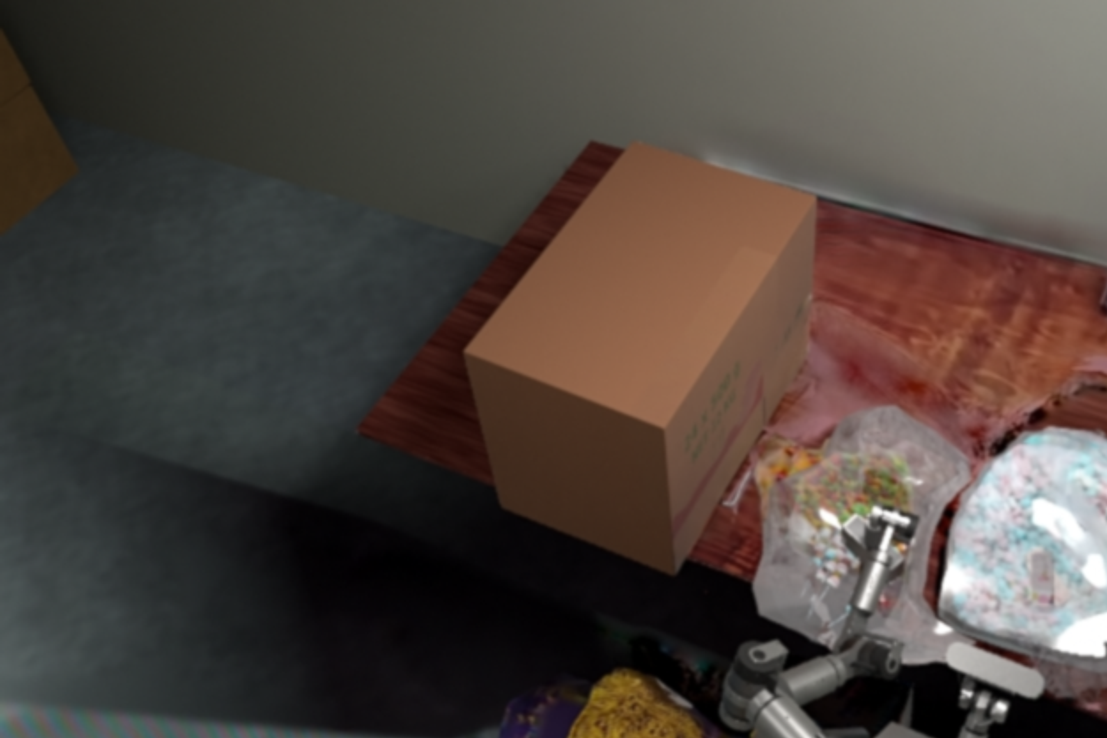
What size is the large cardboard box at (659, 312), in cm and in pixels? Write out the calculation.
Physical size ~ 94.4 cm
Endpoints: (535, 520), (743, 173)
Size in the image = sqrt((743 - 535)**2 + (520 - 173)**2) = 405 px
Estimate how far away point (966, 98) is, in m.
3.39
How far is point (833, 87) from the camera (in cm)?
357.0
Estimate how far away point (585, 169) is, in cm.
408.2
